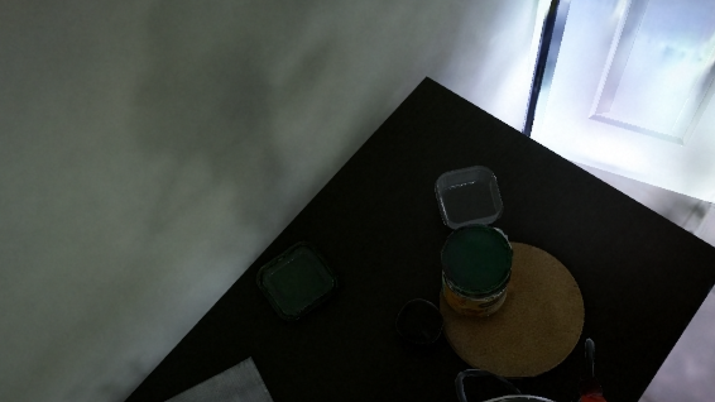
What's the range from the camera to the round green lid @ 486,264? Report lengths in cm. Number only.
96.7

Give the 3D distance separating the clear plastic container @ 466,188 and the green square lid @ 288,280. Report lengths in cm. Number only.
27.8

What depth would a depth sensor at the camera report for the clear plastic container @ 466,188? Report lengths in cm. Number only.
110.6

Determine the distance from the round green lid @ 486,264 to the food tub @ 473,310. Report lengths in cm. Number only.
6.2

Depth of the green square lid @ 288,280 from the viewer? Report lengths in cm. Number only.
105.6

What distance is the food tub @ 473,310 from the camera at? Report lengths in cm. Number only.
98.4

